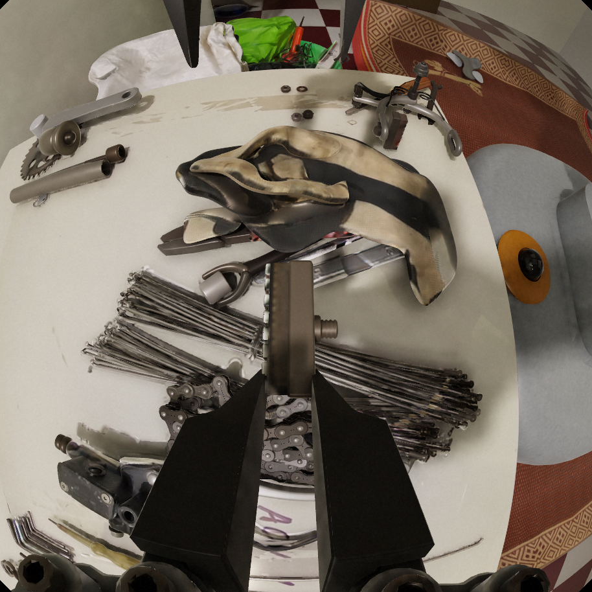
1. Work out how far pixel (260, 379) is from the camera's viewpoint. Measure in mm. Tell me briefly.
69 mm.
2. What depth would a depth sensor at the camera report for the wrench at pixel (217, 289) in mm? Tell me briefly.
About 193 mm.
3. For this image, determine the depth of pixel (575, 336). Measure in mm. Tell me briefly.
Close to 231 mm.
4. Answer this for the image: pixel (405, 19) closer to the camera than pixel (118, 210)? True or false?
false
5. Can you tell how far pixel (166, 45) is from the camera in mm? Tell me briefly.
361 mm or so.
